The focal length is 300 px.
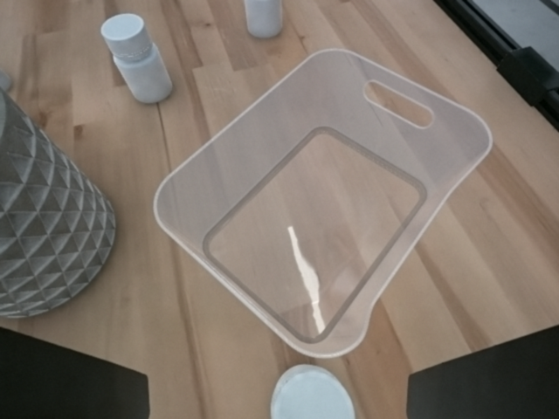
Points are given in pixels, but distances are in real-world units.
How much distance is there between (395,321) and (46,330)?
25.8 centimetres

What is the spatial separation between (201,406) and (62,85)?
360 mm

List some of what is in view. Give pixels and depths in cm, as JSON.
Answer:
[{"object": "clear plastic basket", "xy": [311, 147], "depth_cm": 29.4}, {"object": "white pill bottle", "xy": [150, 87], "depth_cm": 30.9}]

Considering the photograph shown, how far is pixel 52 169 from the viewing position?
0.186 m

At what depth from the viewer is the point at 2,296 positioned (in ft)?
0.609

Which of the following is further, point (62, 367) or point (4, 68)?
point (4, 68)

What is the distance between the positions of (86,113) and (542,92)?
0.463 meters

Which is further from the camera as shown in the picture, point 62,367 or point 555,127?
point 555,127

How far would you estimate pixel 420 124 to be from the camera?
0.308 m

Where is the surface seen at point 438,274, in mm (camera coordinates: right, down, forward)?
(125, 51, 239)

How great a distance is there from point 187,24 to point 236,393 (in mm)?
414

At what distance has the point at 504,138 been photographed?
29.8 centimetres

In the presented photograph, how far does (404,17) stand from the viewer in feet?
1.268

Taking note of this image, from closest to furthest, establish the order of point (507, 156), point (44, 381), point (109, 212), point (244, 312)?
point (44, 381) → point (244, 312) → point (109, 212) → point (507, 156)

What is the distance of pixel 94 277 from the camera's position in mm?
242

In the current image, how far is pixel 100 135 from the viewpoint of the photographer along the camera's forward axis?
309 millimetres

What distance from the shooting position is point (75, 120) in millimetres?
319

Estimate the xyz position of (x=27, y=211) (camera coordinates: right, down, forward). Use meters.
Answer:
(-0.139, 0.001, 0.168)
